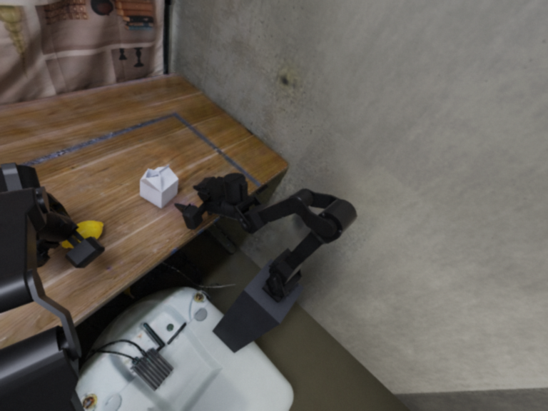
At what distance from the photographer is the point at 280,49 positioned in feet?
2.97

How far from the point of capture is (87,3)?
32.63 inches

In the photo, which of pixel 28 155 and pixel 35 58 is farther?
pixel 35 58

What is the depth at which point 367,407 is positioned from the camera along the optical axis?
146.7cm

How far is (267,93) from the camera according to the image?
3.360ft

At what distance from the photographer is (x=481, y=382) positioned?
1115mm

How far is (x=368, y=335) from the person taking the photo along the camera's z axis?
1418 mm

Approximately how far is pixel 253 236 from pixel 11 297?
1.34 m

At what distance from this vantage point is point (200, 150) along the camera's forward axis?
1.00 metres

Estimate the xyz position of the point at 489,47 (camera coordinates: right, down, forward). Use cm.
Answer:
(51.6, -37.8, 60.4)

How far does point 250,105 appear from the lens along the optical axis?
1.10m

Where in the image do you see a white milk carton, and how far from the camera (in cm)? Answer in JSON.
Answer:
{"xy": [157, 179], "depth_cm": 70.6}

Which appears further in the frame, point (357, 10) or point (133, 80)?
point (133, 80)

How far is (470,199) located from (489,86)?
0.33 meters

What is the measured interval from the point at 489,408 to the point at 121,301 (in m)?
1.86

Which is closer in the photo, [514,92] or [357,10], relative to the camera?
[514,92]

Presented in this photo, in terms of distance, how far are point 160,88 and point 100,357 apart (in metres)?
1.14

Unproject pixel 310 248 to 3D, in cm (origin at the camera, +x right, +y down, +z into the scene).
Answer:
(8.0, 9.4, 55.2)
